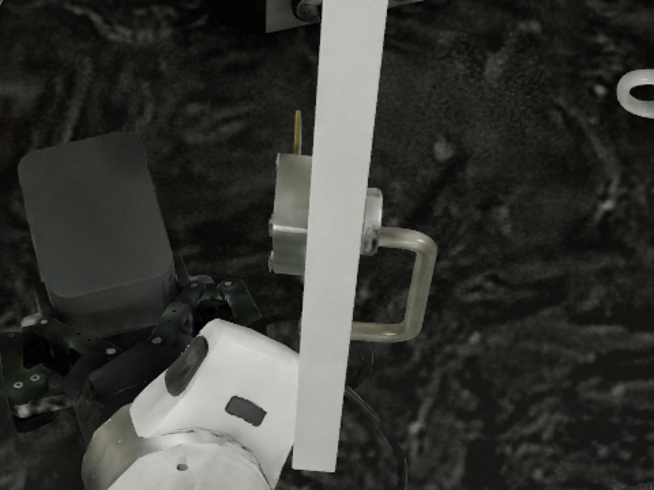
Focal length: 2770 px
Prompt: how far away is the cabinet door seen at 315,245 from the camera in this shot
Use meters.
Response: 0.98 metres.

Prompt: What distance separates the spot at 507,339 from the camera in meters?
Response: 1.73 metres.

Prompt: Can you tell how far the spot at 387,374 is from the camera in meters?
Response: 1.72 metres.

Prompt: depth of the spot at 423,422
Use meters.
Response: 1.71 metres.

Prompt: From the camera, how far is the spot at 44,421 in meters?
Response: 1.45 metres.

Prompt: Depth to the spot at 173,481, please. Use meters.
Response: 1.32 metres.

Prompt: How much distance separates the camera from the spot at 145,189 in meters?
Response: 1.51 metres.

